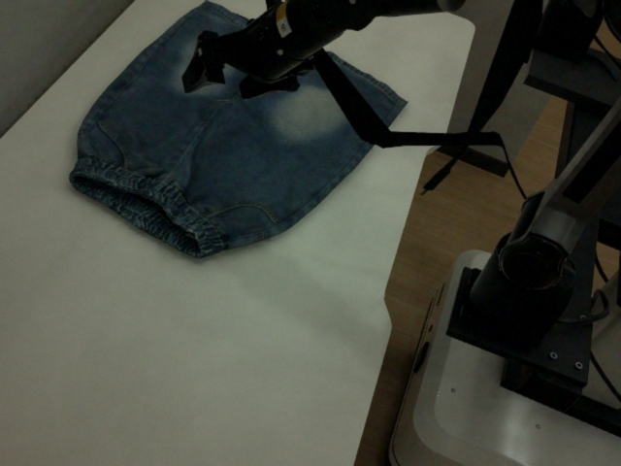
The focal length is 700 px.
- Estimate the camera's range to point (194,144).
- Approximately 40.1 in.
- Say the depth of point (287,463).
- I'd say 30.5 in.
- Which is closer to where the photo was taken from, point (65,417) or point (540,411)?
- That's point (65,417).
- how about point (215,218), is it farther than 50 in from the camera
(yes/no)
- No.
